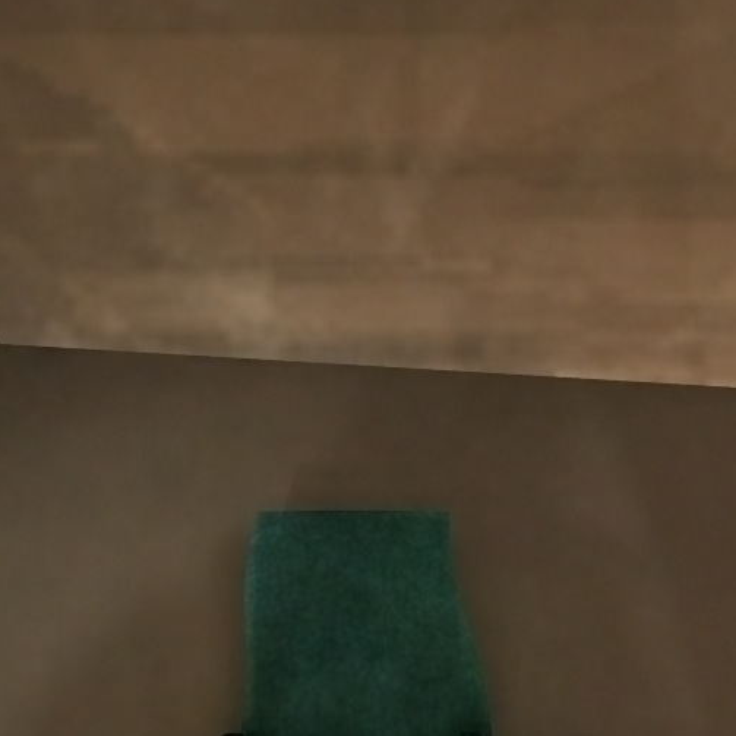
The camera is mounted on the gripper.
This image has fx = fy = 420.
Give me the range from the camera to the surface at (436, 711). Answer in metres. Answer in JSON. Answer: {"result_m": 0.110}
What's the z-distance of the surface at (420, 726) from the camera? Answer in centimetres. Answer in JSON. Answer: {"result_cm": 10.8}
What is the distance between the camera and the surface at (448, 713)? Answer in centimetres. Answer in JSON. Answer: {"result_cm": 11.0}
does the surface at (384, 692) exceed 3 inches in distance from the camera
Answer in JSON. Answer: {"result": true}
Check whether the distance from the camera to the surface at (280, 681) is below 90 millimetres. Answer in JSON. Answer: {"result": false}
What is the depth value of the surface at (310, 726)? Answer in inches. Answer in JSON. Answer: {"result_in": 4.2}
